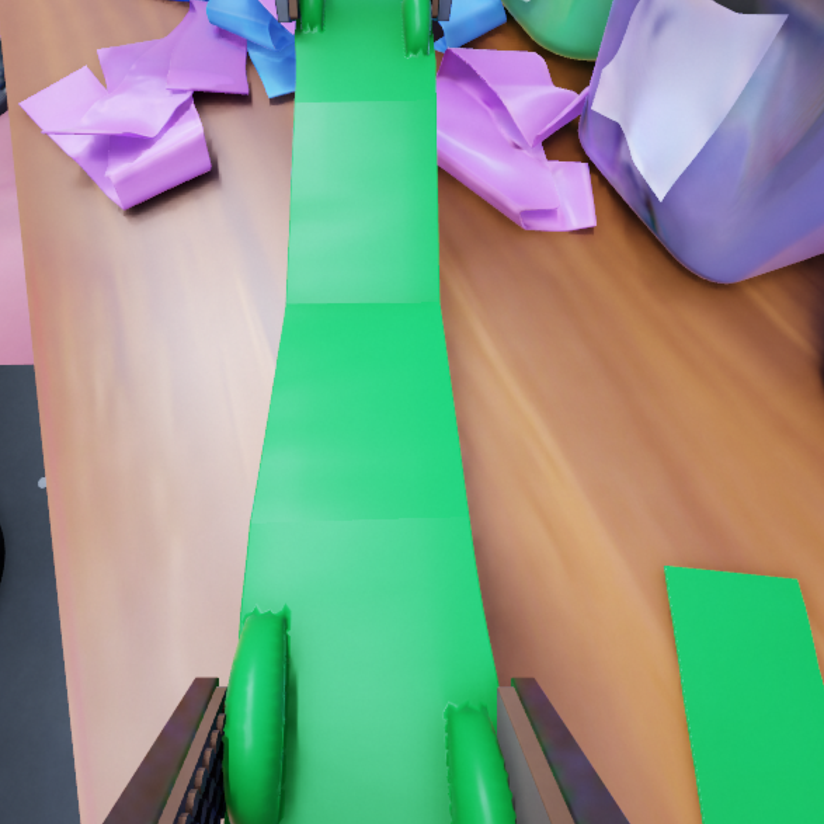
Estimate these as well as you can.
For the jaws to reach the purple band located at 198,44, they need to travel 110 millimeters to the left, 274 millimeters up and 256 millimeters forward.
